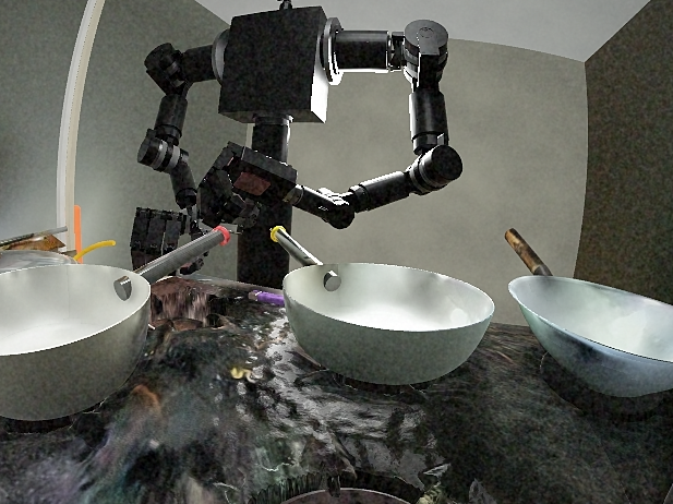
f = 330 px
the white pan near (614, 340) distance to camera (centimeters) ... 35.1
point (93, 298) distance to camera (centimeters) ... 33.0
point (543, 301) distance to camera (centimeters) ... 41.4
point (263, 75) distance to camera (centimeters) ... 83.3
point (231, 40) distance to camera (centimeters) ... 83.2
